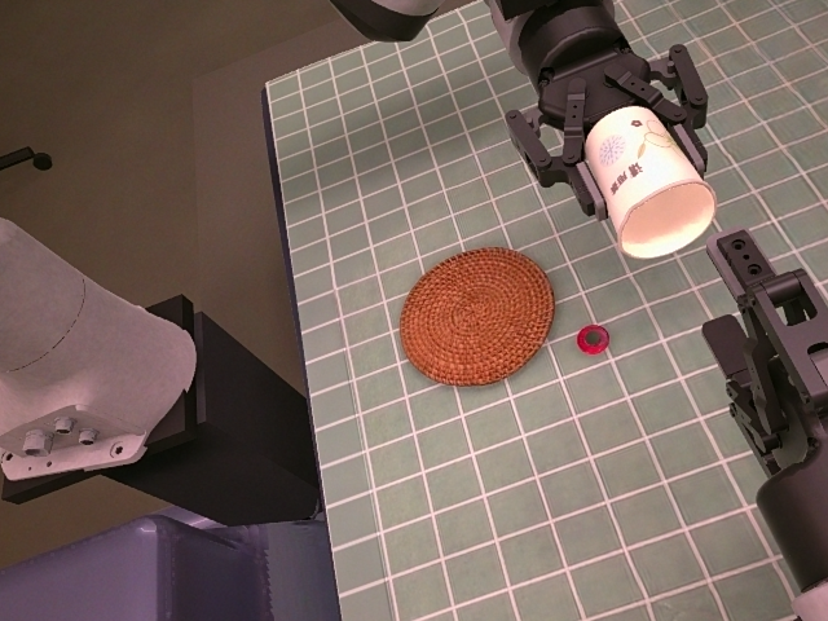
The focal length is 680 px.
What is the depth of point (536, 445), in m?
0.58
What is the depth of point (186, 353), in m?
0.70
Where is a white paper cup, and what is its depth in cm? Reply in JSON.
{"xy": [647, 158], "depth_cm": 41.0}
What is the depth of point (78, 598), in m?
0.58
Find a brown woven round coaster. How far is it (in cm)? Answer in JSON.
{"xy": [480, 299], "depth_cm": 66.2}
